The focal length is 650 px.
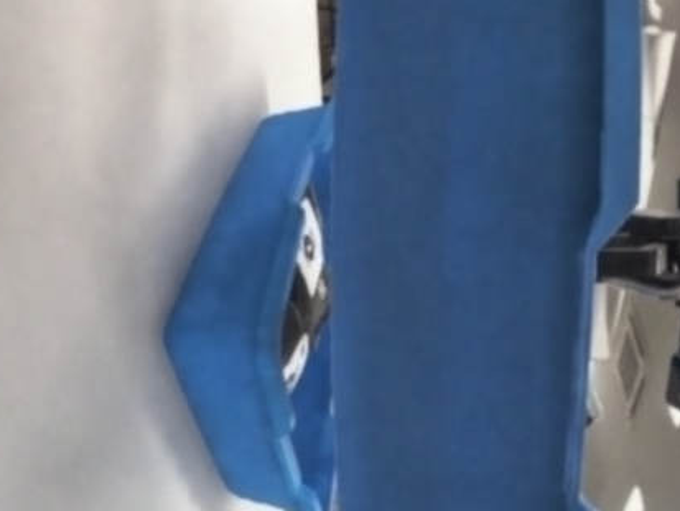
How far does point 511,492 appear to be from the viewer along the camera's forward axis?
0.557ft

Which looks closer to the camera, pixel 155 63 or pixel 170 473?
pixel 155 63

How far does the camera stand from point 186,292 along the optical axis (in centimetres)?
39.5

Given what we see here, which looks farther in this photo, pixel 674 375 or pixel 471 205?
pixel 674 375

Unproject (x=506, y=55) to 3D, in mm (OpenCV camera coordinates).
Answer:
(42, -51, 156)

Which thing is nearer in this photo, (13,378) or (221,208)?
(13,378)

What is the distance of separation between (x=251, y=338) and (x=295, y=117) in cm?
25.3

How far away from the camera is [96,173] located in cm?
30.1

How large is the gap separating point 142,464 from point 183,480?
66mm

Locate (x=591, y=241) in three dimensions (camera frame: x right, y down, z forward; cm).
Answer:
(5.8, -0.3, 14.3)

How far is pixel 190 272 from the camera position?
0.41 m

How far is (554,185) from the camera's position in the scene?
155 mm

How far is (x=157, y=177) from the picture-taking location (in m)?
0.37

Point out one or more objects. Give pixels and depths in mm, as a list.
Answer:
- empty blue bin (447, 419): 172 mm

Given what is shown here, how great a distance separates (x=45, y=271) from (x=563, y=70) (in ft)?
0.72

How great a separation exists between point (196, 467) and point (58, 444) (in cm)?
17.9

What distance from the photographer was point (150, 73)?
1.150ft

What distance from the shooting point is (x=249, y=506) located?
55.1 cm
